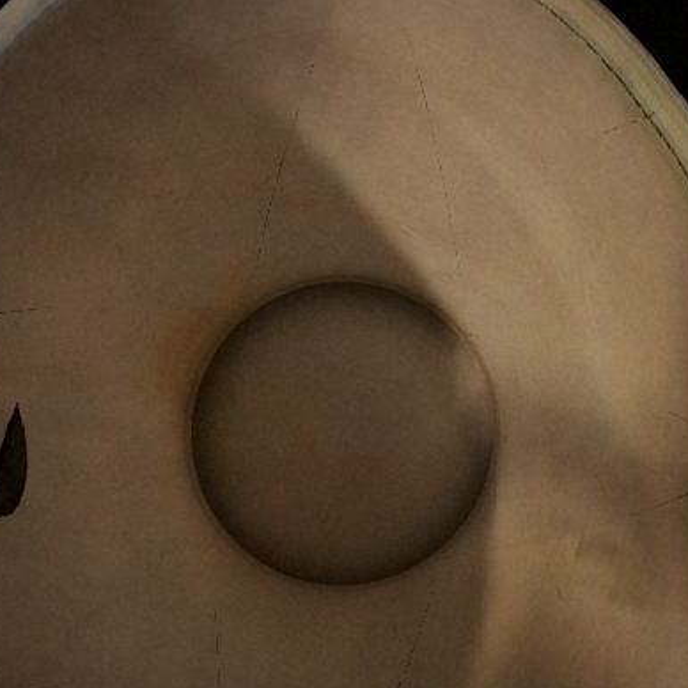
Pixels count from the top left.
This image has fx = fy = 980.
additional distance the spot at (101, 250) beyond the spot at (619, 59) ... 4.0 centimeters
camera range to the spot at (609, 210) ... 10.4 centimeters
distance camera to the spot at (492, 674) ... 12.4 centimeters
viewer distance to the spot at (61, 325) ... 12.2 centimeters
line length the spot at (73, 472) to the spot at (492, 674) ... 5.9 centimeters
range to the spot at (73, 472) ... 12.6 centimeters
